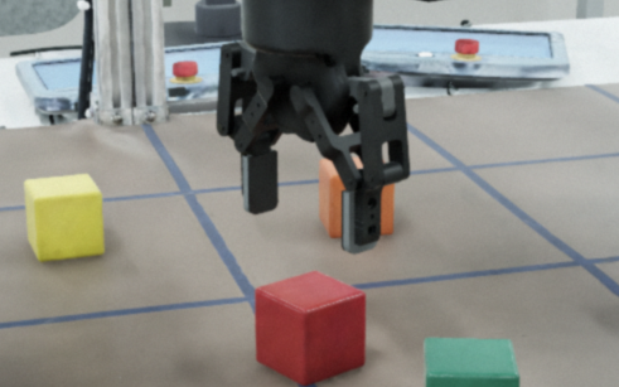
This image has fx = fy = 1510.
- the green block at (468, 385) z distance from camera: 0.794m
- the red block at (328, 318) distance to camera: 0.889m
- sensor-to-pixel (172, 256) distance: 1.104m
- the green block at (468, 385) distance from the yellow block at (78, 217): 0.396m
- the yellow block at (78, 217) observed depth: 1.089m
